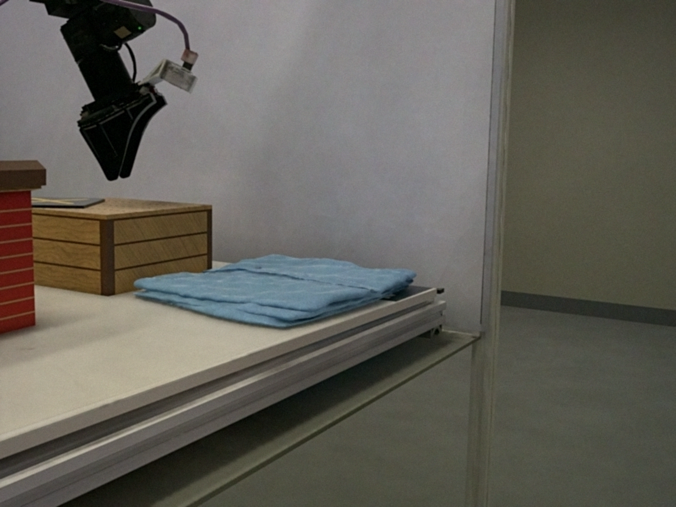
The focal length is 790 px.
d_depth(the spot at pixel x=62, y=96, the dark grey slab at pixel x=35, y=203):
18.1 inches.
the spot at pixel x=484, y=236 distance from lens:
43.9 inches.
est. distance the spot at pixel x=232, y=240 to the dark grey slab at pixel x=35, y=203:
14.6 inches.
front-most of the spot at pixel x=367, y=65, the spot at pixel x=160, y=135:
The spot at pixel x=367, y=65.
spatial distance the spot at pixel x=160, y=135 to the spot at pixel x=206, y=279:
19.0 inches.
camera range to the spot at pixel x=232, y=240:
52.7 inches.
